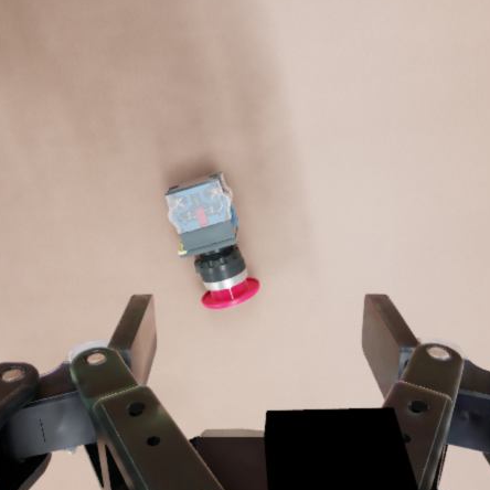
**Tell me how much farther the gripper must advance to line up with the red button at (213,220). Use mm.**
112 millimetres or so.

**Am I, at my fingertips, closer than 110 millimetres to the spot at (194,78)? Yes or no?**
no

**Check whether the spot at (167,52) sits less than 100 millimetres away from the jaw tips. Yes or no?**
no

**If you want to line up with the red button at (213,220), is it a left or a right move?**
Left for the red button at (213,220).

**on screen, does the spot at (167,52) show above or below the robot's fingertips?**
The spot at (167,52) appears above the robot's fingertips in the 2D image.

